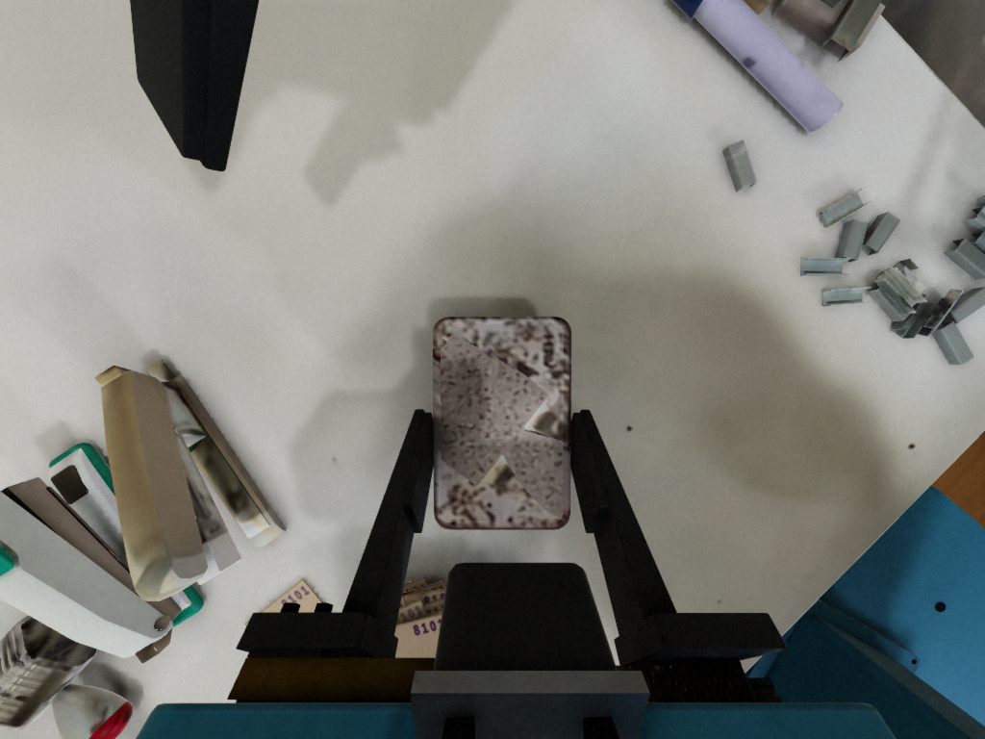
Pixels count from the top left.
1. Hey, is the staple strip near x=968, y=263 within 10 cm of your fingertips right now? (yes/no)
no
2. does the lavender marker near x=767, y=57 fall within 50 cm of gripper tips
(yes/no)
yes
